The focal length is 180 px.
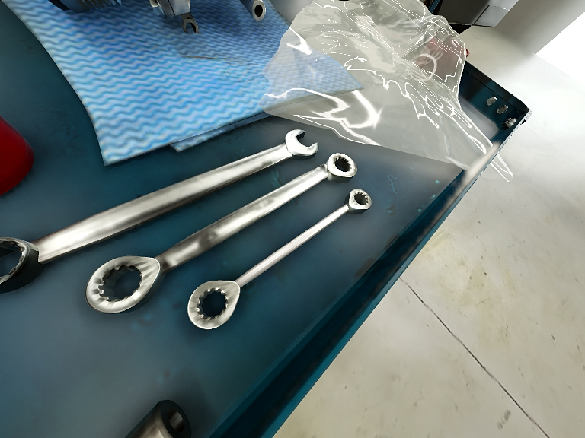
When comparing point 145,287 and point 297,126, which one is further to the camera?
point 297,126

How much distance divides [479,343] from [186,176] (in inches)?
59.13

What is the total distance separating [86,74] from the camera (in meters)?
0.122

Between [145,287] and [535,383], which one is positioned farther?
[535,383]

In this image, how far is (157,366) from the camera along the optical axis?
72 millimetres

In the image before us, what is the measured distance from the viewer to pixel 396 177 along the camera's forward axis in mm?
162

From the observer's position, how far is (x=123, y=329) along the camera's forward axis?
74 millimetres

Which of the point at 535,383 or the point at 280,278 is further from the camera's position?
the point at 535,383

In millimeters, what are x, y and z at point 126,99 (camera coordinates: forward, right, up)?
(119, -108, 78)

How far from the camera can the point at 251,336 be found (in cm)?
8.4

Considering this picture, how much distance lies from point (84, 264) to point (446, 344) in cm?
133.9

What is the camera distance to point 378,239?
126 millimetres

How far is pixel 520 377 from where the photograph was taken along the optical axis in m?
0.930

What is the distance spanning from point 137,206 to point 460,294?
149.8cm

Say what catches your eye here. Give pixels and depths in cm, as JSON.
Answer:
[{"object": "small silver ring wrench", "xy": [363, 198], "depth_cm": 13.1}, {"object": "clear plastic bag", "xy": [380, 61], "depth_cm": 20.9}, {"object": "silver metal compressor", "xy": [181, 11], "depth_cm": 15.2}, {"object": "silver combination wrench", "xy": [145, 207], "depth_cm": 9.1}]

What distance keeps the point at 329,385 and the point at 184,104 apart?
3.184 feet

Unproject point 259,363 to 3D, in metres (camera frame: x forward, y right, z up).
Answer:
(0.080, -0.014, -0.063)

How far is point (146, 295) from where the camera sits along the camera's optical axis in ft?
0.243
